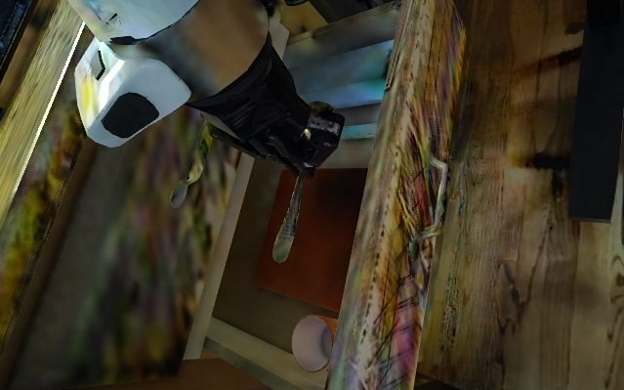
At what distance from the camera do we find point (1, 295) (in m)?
0.238

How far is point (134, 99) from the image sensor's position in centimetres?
19.0

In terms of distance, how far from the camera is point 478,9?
1.107 metres

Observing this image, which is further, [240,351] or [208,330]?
[208,330]

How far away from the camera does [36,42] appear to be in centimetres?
43.9

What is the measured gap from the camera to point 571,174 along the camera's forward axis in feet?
2.431

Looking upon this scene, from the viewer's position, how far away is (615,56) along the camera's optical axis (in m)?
0.752

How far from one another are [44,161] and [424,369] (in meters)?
0.927

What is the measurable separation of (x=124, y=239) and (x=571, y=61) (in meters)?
1.086

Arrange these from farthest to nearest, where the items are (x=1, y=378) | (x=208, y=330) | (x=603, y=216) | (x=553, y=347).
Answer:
(x=553, y=347) > (x=603, y=216) > (x=208, y=330) > (x=1, y=378)

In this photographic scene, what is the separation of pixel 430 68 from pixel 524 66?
0.800 metres

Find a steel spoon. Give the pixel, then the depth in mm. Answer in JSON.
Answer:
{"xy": [285, 236], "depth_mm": 357}

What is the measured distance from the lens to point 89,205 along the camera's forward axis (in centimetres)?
30.2

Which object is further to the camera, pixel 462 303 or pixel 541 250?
pixel 462 303

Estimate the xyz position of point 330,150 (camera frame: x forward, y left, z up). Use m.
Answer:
(0.285, -0.015, 0.037)

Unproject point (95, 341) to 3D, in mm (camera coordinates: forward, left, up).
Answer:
(310, 194, -131)

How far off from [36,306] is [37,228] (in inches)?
3.24

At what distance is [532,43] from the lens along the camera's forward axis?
0.966 metres
